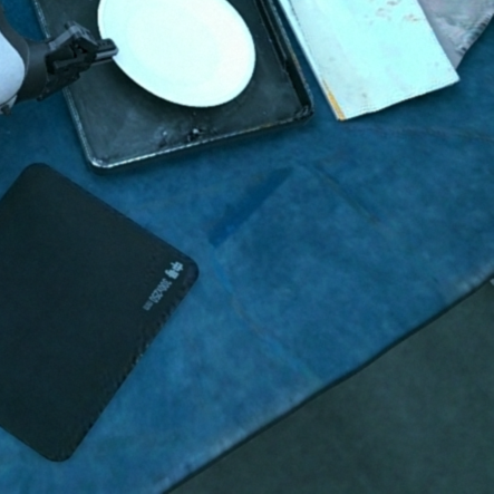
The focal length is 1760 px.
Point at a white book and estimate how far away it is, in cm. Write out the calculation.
Pixel: (348, 34)
Opposite edges: (307, 62), (420, 5)
Size in the image = √((420 − 307)² + (62 − 5)²) = 127 px
Actual size ≈ 16.1 cm
Depth = focal length × actual size ÷ size in the image = 1760 × 16.1 ÷ 127 = 223.1 cm
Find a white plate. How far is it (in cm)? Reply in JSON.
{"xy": [210, 47], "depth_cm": 219.4}
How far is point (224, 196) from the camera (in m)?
2.124
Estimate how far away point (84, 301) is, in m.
2.050
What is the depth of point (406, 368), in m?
2.827
